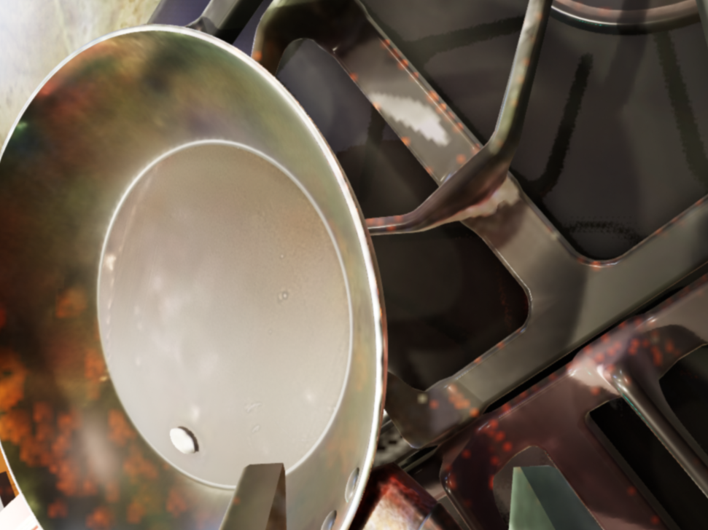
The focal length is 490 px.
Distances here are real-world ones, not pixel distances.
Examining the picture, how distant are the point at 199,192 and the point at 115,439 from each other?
0.395 ft

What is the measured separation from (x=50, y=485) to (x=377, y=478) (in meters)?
0.160

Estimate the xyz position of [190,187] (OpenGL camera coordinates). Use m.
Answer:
(-0.067, 0.032, -0.203)

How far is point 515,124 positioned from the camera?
0.146 meters

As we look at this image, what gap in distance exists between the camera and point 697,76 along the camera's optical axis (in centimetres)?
16.7

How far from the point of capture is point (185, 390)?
0.209 m

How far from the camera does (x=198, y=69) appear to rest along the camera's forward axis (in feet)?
0.549

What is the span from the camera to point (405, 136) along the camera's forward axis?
0.629ft

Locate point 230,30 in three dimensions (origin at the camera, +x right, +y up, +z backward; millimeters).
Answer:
(-61, 115, -242)

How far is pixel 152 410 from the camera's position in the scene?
0.220 meters

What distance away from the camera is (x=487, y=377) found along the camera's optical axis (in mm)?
179

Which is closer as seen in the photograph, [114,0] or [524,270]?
[524,270]

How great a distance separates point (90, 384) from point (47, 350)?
0.025 meters

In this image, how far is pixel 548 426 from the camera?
169 mm

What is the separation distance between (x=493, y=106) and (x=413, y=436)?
0.133 metres

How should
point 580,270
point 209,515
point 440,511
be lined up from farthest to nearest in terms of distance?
1. point 209,515
2. point 580,270
3. point 440,511
